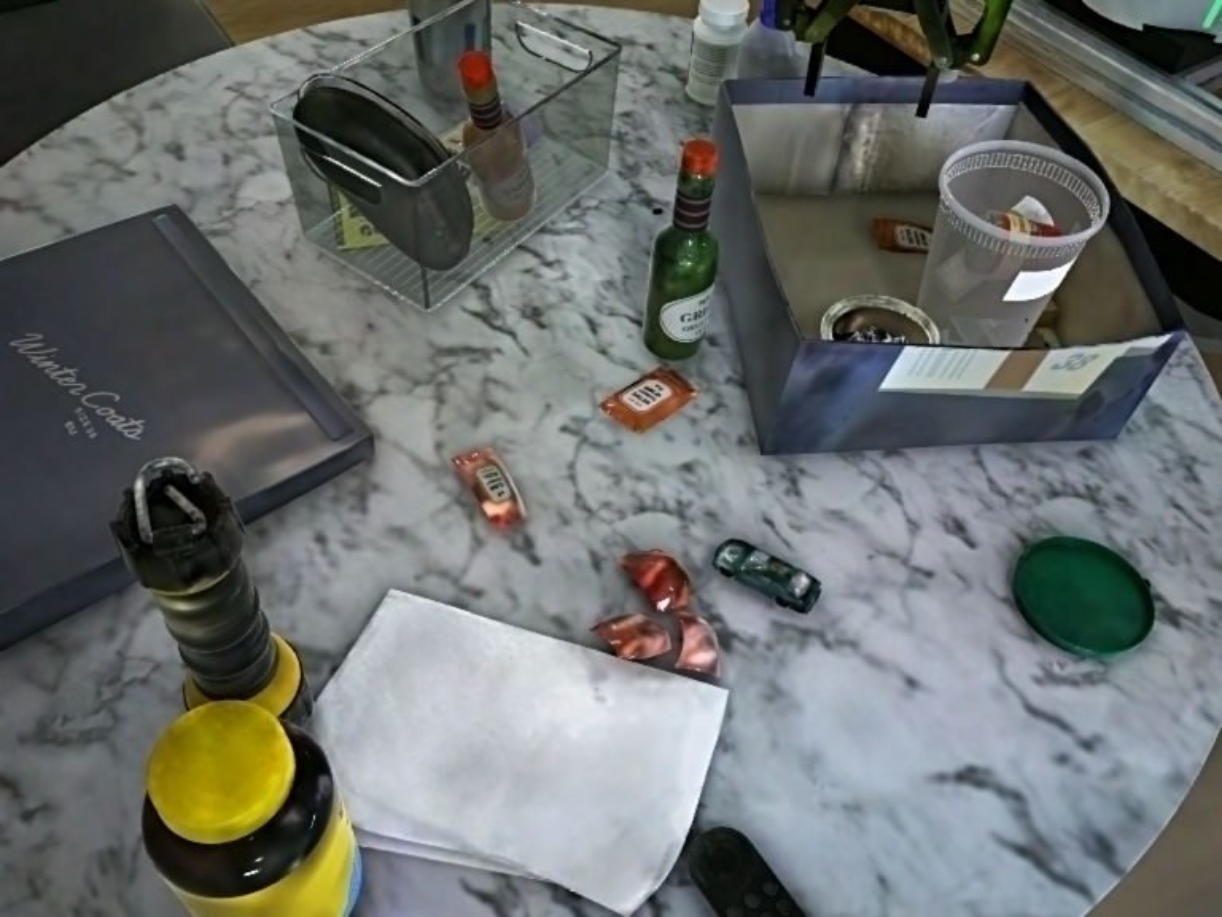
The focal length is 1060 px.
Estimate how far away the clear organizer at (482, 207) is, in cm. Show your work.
Real size ≈ 19.7 cm
Opposite edges: (403, 32), (517, 244)
Apparent size = √((517 − 403)² + (244 − 32)²) = 241 px
Depth = focal length × real size / apparent size = 1060 × 19.7 / 241 = 86.6 cm
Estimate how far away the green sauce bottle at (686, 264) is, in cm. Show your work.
Real size ≈ 4.8 cm
Opposite edges: (651, 260), (717, 268)
Apparent size = √((717 − 651)² + (268 − 260)²) = 66 px
Depth = focal length × real size / apparent size = 1060 × 4.8 / 66 = 77.1 cm
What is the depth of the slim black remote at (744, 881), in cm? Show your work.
Real size ≈ 3.9 cm
Opposite edges: (711, 907), (768, 864)
Apparent size = √((768 − 711)² + (907 − 864)²) = 71 px
Depth = focal length × real size / apparent size = 1060 × 3.9 / 71 = 58.2 cm
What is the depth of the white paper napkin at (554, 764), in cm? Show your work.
Real size ≈ 22.6 cm
Opposite edges: (321, 693), (695, 808)
Apparent size = √((695 − 321)² + (808 − 693)²) = 391 px
Depth = focal length × real size / apparent size = 1060 × 22.6 / 391 = 61.3 cm
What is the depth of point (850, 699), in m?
0.65
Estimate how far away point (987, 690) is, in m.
0.66
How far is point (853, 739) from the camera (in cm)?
63.4
